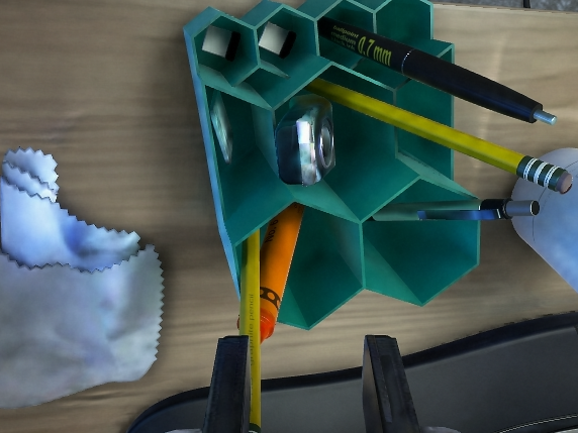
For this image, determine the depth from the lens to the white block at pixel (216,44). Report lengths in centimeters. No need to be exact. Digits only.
28
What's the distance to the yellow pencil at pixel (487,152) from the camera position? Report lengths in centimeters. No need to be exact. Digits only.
22
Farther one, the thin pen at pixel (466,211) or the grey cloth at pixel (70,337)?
grey cloth
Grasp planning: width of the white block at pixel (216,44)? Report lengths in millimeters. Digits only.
15
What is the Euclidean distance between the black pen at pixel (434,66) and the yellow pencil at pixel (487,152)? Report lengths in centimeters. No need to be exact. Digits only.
4
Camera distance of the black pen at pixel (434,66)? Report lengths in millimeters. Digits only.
226
